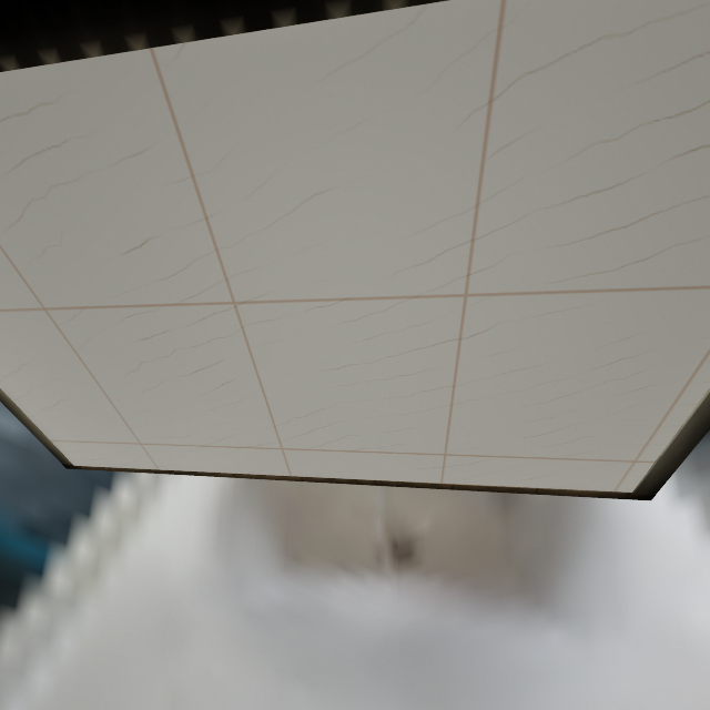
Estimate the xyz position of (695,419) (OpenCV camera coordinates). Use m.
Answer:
(1.353, 0.258, 1.205)

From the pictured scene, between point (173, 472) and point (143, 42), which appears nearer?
point (143, 42)

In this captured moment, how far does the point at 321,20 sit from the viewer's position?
27.61 inches

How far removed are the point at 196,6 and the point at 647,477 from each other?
2340 mm

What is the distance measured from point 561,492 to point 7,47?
101.92 inches

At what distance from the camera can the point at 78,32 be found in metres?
0.76

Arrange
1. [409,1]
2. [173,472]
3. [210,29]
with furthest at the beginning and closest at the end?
[173,472]
[210,29]
[409,1]

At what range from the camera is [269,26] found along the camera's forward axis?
2.348 ft

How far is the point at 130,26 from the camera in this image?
74.2cm

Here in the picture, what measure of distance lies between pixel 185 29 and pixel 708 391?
2.00 metres

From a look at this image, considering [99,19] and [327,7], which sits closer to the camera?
[327,7]

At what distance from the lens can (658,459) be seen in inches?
53.24

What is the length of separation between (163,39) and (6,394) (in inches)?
75.00

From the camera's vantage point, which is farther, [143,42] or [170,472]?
[170,472]

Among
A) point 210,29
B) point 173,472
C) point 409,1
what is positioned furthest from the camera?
point 173,472

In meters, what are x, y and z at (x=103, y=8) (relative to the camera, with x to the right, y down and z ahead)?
(-0.605, -0.834, 0.729)

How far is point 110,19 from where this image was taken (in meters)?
0.74

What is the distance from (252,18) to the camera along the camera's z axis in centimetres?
71.1

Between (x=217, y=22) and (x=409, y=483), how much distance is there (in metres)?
1.86

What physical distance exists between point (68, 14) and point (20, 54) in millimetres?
189

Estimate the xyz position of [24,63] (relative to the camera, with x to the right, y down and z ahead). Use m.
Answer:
(-0.878, -0.775, 0.806)

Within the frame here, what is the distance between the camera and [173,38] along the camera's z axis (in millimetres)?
746

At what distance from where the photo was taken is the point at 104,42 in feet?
2.51
